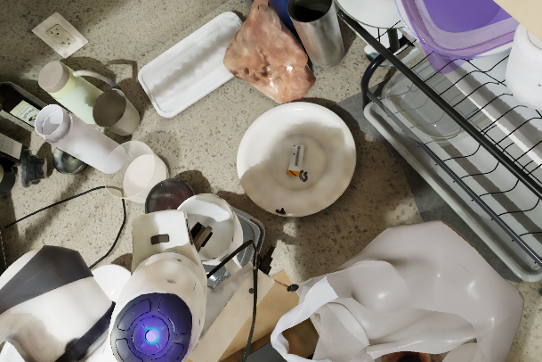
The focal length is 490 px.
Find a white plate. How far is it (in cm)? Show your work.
Pixel: (264, 143)
Endpoints: (236, 159), (355, 159)
Size in pixels = 355 - 236 = 119 px
Physical size: about 22.6 cm
Distance = focal length * physical size / size in pixels = 490 * 22.6 / 119 = 93.1 cm
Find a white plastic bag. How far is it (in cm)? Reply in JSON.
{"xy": [414, 283], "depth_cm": 71.6}
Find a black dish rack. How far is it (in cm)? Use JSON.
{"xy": [413, 78], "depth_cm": 59.2}
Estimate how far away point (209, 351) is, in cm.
58.6
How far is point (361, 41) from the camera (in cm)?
101.7
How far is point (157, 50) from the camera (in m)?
1.227
